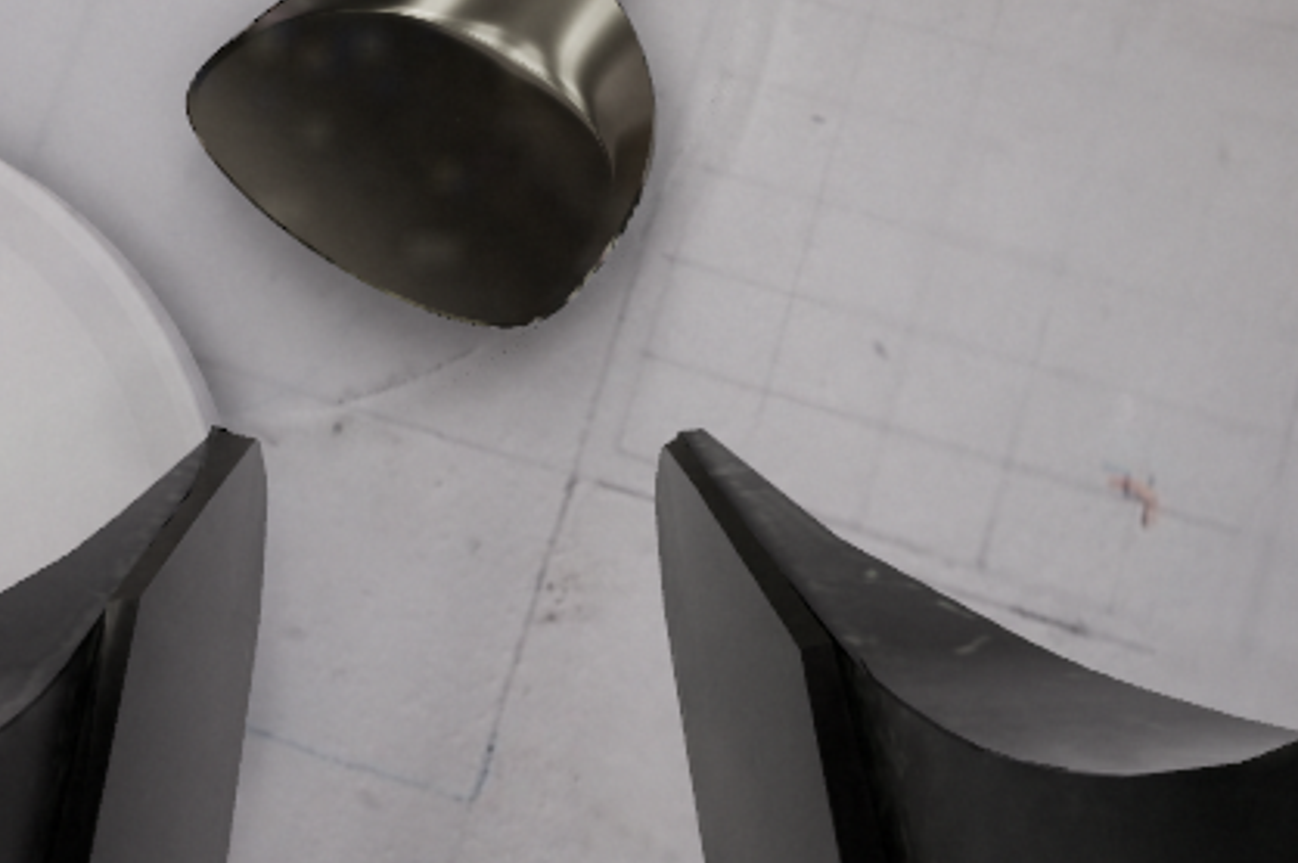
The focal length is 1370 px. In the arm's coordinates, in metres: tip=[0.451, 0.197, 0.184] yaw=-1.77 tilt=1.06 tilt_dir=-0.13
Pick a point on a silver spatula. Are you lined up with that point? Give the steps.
Silver spatula: at (361, 94)
Going straight down, the gripper lands at: (528, 482)
Error right in the picture ≈ -0.029 m
Error up in the picture ≈ 0.074 m
Picture right, in the arm's axes = (cos(yaw), sin(yaw)) = (cos(-1.77), sin(-1.77)) = (-0.198, -0.980)
Picture up, in the arm's axes = (-sin(yaw), cos(yaw)) = (0.980, -0.198)
Move = error right × picture right + error up × picture up = -0.029 × (-0.198, -0.980) + 0.074 × (0.980, -0.198) = (0.078, 0.014) m
Target = tip + move = (0.451, 0.197) + (0.078, 0.014) = (0.529, 0.211) m
Distance to move = √(0.078² + 0.014²) = 0.079 m
Lined up (within 0.02 m)? 0.079 ≥ 0.02, so no
